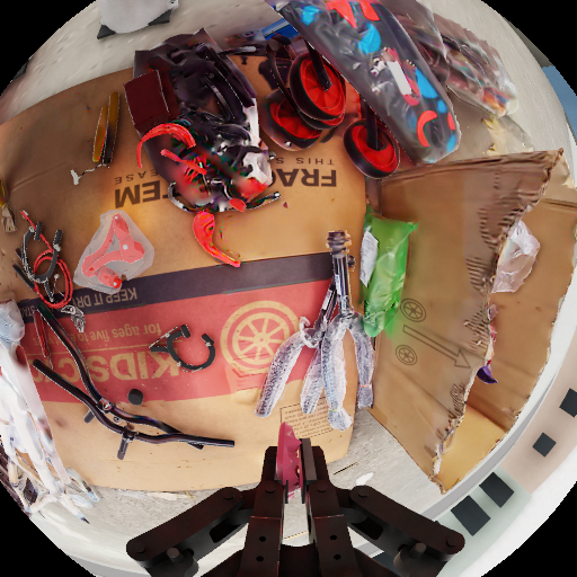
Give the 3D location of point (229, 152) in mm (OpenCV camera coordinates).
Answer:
(-93, -213, 325)

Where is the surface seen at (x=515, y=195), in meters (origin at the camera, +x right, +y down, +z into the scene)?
(0.289, -0.118, 0.189)

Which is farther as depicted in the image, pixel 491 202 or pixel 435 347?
pixel 435 347

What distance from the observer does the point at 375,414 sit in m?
0.572

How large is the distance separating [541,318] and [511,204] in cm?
38.3

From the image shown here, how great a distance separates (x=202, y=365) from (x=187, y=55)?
59.9cm

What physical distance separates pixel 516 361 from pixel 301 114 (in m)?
0.772

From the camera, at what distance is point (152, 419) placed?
0.422 m

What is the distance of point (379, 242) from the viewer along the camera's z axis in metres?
0.415

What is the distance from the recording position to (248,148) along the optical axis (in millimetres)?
326

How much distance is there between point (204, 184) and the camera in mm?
331

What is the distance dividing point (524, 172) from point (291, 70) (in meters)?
0.357

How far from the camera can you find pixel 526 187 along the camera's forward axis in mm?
169

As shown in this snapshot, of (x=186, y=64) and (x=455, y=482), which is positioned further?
(x=455, y=482)

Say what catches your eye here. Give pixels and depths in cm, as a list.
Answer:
- green plastic packet (383, 295): 42.4 cm
- pink scrap (284, 468): 8.7 cm
- wrapped fork (271, 397): 48.2 cm

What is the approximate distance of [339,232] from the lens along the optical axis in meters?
0.387

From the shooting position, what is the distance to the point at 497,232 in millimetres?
220

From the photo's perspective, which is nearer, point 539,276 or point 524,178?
point 524,178
